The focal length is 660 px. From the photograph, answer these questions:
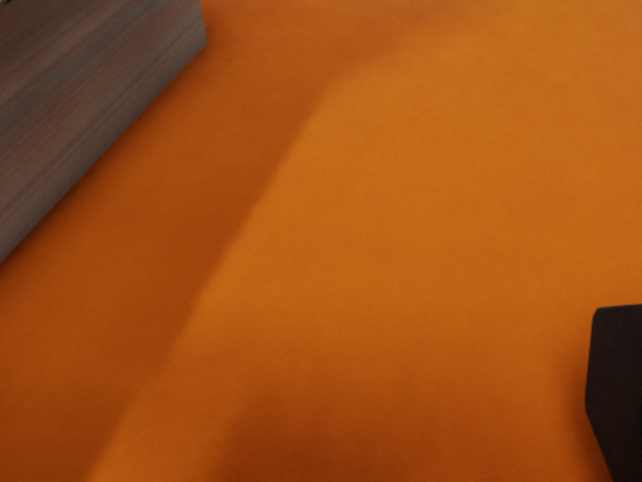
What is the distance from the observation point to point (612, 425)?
7.8 centimetres

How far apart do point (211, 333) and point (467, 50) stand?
0.111 meters

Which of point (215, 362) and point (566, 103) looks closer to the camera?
point (215, 362)

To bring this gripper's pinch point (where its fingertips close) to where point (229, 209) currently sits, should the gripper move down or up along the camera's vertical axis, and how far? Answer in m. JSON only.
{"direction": "up", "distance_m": 0.021}

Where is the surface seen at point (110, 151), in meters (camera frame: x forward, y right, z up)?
(0.144, -0.045, 0.019)

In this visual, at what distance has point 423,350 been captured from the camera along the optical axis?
0.348ft

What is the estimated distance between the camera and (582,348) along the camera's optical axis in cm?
10.6

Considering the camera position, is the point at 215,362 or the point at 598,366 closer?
the point at 598,366

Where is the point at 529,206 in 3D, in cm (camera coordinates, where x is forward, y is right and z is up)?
(13.1, 4.1, 0.7)

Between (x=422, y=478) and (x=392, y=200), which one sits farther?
(x=392, y=200)

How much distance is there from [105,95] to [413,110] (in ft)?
0.226

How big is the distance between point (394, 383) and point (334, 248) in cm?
3.1

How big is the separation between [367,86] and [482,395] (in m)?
0.089

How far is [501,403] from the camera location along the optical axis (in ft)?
0.325

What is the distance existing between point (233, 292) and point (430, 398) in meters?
0.038

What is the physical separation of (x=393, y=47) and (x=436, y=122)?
36mm

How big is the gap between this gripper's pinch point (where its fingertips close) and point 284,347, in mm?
21

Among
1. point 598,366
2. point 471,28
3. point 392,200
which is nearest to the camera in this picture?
point 598,366

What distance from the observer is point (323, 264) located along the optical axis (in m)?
0.120

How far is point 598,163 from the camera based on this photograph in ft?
0.464

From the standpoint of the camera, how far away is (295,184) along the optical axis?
13.6 centimetres

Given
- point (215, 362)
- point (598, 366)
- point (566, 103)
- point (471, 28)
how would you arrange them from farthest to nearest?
1. point (471, 28)
2. point (566, 103)
3. point (215, 362)
4. point (598, 366)

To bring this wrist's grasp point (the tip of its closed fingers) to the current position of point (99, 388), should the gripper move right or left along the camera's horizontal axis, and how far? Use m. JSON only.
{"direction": "left", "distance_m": 0.019}

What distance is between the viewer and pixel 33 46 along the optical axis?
11.5 cm

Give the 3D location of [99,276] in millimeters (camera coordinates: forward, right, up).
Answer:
(118, -39, -6)

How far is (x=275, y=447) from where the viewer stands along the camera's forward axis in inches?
3.69

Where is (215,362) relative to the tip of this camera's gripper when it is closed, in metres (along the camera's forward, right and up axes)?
(0.018, -0.003, -0.004)
